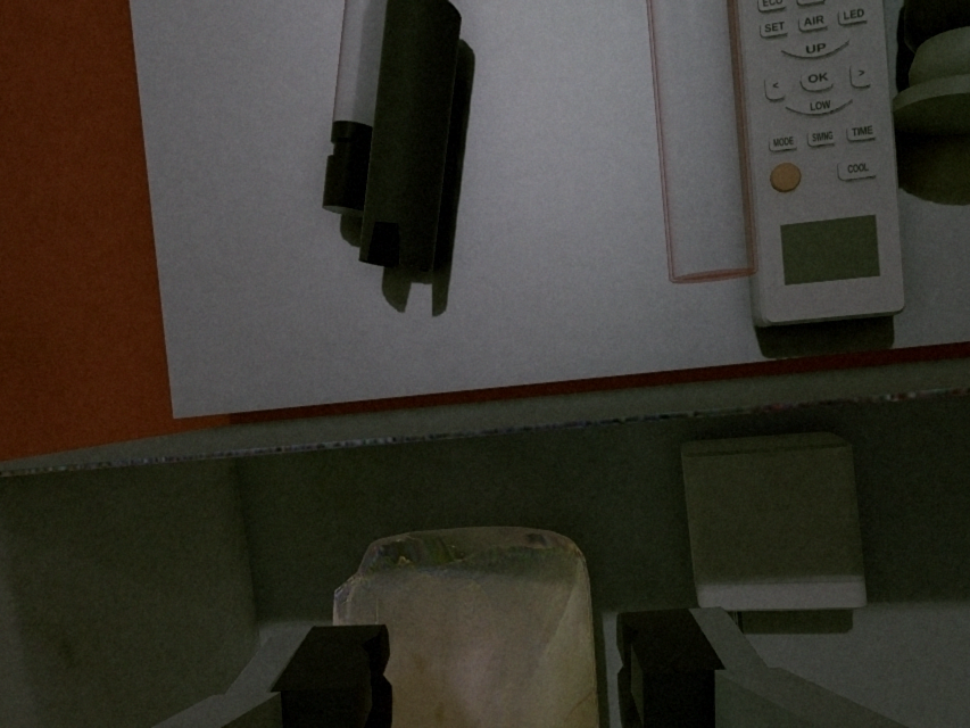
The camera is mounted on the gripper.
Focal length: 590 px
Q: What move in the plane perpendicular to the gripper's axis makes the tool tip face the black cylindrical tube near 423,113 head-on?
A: 2.8 centimetres to the left, 11.8 centimetres up
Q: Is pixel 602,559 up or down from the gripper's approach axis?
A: down
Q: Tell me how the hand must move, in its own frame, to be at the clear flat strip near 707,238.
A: 6.1 centimetres to the right, 7.4 centimetres up, 9.8 centimetres forward
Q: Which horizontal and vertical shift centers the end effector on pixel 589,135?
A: 2.9 centimetres to the right, 11.5 centimetres up
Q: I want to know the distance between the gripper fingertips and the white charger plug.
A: 14.2 centimetres
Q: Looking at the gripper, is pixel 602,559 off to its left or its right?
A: right
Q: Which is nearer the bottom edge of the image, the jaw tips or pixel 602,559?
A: the jaw tips
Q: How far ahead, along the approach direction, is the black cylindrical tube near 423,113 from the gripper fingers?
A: 12.1 centimetres
